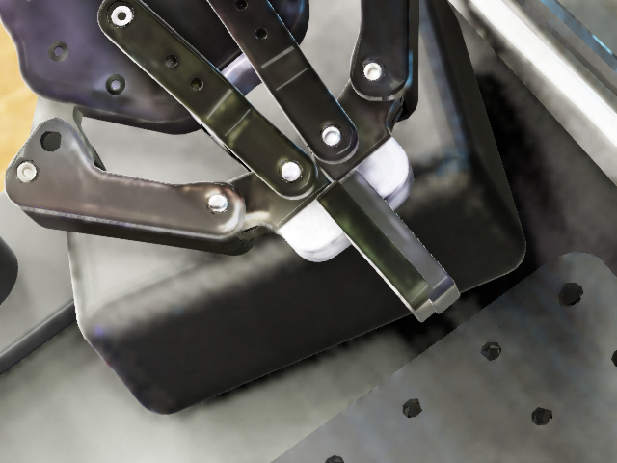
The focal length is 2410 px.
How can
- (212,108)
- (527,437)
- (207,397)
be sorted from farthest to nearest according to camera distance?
(207,397) → (527,437) → (212,108)

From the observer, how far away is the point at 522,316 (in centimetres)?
63.4

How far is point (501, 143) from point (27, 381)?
0.503 feet

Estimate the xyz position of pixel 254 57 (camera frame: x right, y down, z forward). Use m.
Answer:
(-0.013, -0.042, 0.576)

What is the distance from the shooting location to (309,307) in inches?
24.89

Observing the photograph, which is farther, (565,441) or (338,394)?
(338,394)

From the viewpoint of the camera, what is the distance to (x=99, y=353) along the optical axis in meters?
0.636

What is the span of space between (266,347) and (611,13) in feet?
0.426

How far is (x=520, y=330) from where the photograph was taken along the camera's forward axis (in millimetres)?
632

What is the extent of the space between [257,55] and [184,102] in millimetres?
21

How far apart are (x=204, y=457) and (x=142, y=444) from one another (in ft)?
0.068

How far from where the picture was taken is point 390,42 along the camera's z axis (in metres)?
0.577

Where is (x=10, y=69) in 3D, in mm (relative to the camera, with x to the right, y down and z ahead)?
(-239, -130, 1933)

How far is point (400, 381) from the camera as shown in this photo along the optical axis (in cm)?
63.7

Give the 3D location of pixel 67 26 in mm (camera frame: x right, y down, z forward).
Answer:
(-59, -50, 592)

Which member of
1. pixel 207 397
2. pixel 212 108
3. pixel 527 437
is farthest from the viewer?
pixel 207 397

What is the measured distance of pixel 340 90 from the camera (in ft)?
2.088

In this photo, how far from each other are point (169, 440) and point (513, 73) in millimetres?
145

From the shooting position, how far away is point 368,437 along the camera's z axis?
2.071 feet

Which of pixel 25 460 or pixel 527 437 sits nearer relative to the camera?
pixel 527 437

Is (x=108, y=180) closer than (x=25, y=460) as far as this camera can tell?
Yes

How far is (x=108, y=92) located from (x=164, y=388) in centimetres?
9.6

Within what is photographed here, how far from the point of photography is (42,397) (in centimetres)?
69.3
